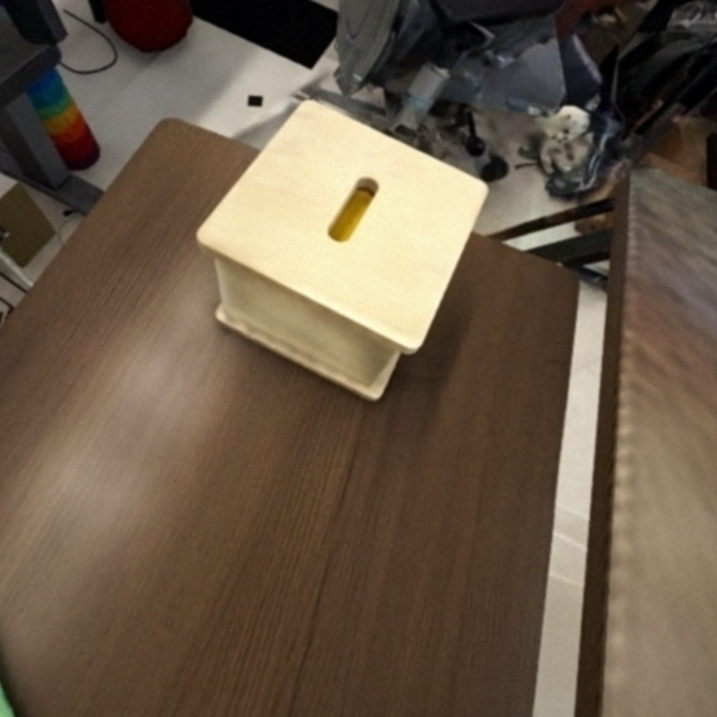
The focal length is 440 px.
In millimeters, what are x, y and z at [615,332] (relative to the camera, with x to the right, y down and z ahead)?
(156, -16, 273)

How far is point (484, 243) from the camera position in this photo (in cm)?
44.0

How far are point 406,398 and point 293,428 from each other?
0.095 meters

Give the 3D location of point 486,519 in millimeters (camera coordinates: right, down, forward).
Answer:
(96, 121, 343)

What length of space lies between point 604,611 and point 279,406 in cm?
23.1

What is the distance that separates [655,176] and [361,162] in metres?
0.218

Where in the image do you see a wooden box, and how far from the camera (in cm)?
[367,275], 26.7 cm

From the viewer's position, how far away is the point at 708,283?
0.297m

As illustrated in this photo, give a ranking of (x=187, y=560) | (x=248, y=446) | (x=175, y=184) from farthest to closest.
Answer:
(x=175, y=184) → (x=248, y=446) → (x=187, y=560)

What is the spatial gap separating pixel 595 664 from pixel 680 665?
39mm

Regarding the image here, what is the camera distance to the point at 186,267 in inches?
14.41

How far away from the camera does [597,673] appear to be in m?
0.201

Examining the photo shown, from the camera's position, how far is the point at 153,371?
1.085 feet

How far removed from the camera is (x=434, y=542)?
32.9cm

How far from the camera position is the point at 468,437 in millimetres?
363

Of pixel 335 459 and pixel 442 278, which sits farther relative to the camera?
pixel 335 459

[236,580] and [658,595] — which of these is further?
[236,580]

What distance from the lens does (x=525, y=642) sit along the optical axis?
31.8cm
